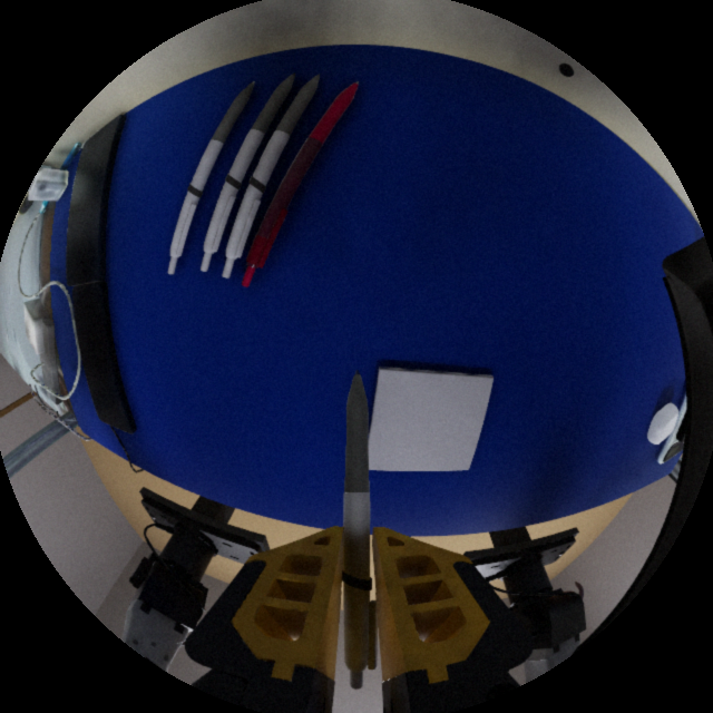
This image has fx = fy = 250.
the white pen at (256, 179) range from camera - 11.1 cm
foreground pick, the red pen at (282, 196) vs the black phone at (98, 314) - the red pen
the white square at (445, 403) depth (from camera) - 15.3 cm
the point at (521, 247) depth value - 12.2 cm
the point at (204, 279) z distance from camera - 14.2 cm
spatial distance the white square at (445, 403) to the point at (259, 281) - 13.8 cm
